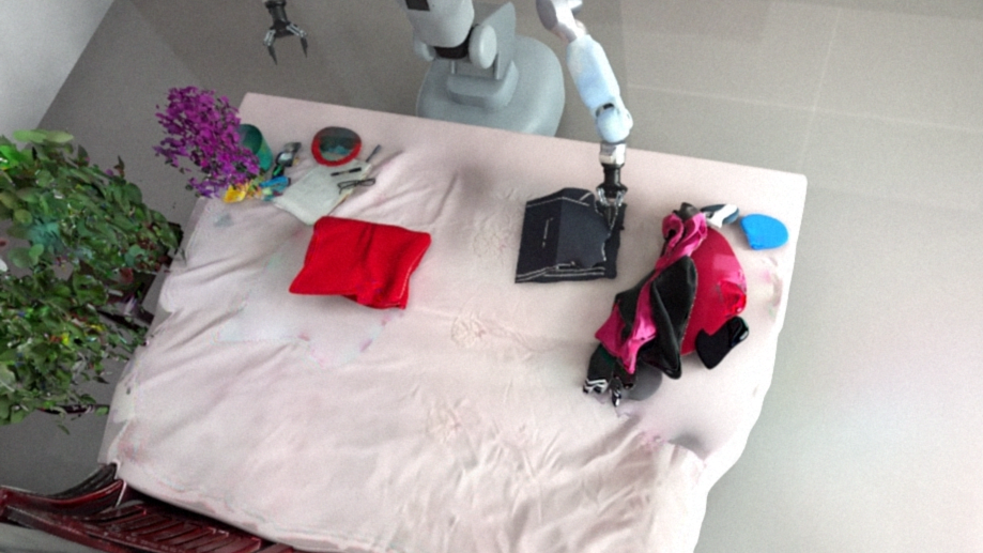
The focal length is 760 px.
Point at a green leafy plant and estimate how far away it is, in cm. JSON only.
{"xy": [45, 308], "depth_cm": 216.5}
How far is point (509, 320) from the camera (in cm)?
234.0
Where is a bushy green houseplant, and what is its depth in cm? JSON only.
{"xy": [41, 199], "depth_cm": 220.7}
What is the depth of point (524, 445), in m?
2.195
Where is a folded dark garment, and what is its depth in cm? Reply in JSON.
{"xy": [585, 236], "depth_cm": 230.4}
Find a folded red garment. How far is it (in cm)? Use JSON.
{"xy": [366, 254], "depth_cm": 240.5}
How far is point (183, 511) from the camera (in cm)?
235.7
